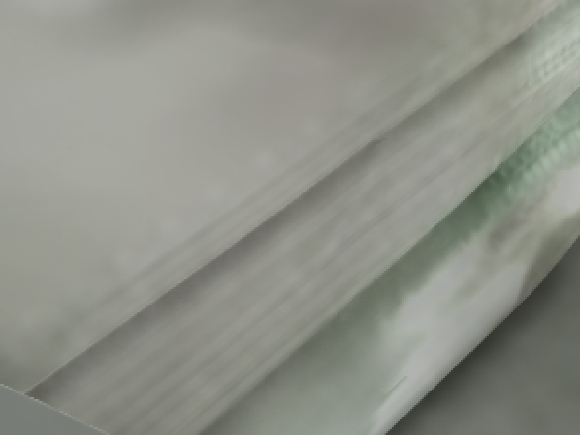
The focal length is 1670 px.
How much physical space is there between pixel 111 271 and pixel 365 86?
0.054 metres

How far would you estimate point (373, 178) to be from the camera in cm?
23.1

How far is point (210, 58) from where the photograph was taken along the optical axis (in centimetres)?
22.9

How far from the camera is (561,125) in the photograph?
0.933 ft

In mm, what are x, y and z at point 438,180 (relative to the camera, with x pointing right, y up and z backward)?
(22, 5, -250)

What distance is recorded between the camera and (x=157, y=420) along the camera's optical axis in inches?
7.92

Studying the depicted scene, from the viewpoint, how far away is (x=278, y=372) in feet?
0.741

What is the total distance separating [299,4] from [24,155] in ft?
0.189

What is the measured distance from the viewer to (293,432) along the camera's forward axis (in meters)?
0.223

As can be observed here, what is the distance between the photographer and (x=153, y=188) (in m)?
0.200

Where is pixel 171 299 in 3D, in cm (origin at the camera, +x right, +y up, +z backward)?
(-1.4, -1.0, -20.0)

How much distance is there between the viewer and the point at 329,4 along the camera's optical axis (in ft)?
0.804

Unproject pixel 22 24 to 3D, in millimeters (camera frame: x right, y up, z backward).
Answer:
(-38, 28, -238)

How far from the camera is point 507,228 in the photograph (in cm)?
26.7

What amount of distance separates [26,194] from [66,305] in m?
0.021
